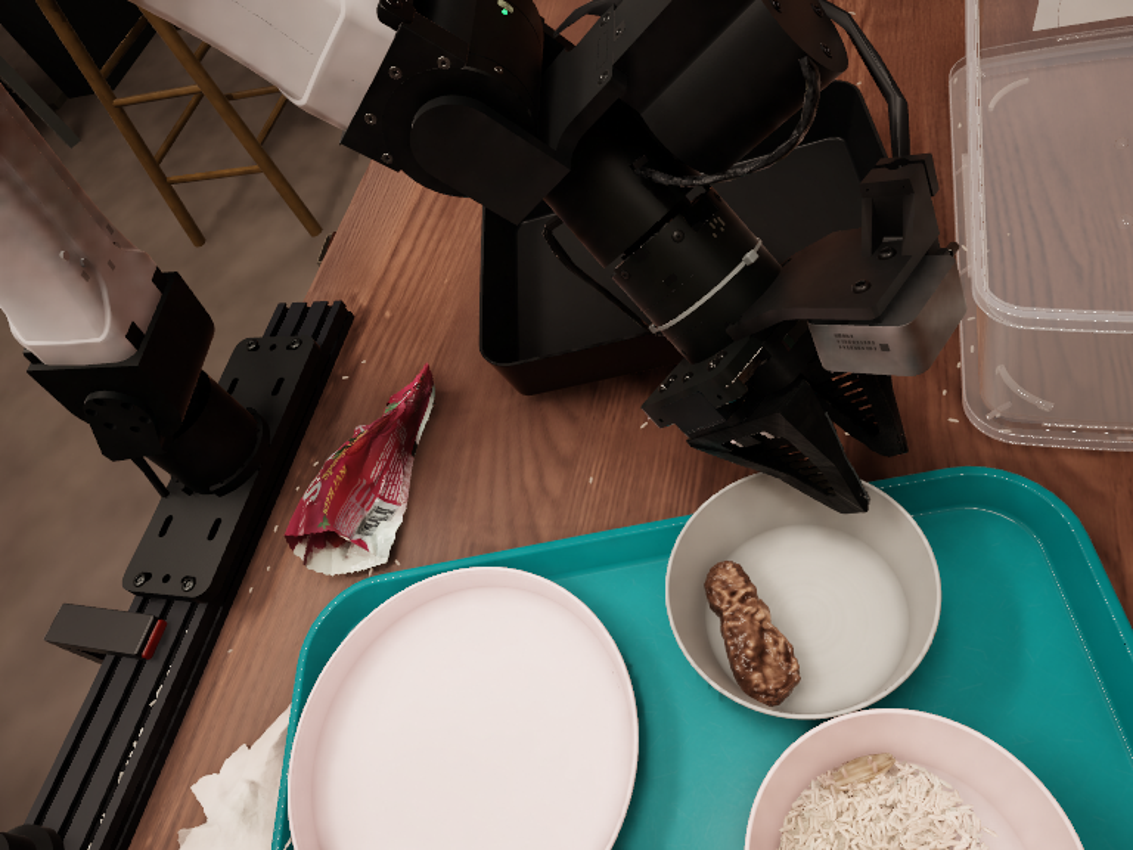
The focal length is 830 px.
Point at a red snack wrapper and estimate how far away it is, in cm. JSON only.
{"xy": [350, 496], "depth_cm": 51.6}
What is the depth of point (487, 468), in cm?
52.7
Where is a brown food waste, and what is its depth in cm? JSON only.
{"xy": [760, 669], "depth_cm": 38.2}
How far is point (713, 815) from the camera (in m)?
0.37
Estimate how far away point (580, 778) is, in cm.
39.8
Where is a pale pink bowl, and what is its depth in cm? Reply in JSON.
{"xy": [946, 750], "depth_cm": 33.6}
